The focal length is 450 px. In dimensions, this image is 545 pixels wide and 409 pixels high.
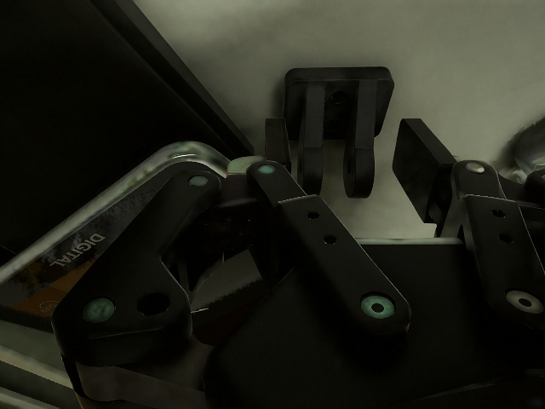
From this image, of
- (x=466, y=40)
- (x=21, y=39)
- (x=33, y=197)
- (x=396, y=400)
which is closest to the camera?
(x=396, y=400)

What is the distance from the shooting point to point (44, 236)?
0.181 meters

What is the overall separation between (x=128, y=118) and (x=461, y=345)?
12.4 cm

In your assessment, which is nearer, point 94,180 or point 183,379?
point 183,379

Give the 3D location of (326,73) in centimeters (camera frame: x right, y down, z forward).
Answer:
(2.0, -4.8, 16.6)

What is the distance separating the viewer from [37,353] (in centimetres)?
23.4

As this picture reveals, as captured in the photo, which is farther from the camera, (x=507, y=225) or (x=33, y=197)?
(x=33, y=197)

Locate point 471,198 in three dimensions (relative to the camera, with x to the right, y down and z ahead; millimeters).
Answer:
(45, -1, 105)

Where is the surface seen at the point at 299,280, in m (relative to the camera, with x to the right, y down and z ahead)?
(0.005, 0.015, 0.090)

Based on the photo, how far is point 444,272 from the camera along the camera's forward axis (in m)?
0.093

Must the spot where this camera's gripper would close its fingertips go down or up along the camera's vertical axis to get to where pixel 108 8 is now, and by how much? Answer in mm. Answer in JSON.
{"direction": "up", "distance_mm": 32}

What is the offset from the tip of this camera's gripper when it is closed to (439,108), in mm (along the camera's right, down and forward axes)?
(43, -15, 16)

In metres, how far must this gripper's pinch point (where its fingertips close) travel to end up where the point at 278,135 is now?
0.032

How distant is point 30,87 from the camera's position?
14.0 centimetres

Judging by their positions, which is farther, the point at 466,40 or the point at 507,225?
the point at 466,40

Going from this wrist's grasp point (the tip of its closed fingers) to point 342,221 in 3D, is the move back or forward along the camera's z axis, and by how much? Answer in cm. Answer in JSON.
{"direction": "forward", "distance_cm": 7.0}

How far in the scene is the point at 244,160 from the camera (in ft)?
0.453

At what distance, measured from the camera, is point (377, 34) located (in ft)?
0.530

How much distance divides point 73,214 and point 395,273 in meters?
0.132

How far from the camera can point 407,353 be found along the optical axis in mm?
76

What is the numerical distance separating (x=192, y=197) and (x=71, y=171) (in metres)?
0.088

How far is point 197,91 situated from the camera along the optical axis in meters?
0.160

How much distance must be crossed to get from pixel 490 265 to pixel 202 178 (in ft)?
0.227

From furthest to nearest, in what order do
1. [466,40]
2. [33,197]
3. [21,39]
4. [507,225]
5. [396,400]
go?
[33,197] > [466,40] > [21,39] > [507,225] > [396,400]

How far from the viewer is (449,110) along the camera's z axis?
18.8cm

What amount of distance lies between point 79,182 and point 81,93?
49mm

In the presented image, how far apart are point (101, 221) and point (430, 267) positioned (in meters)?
0.125
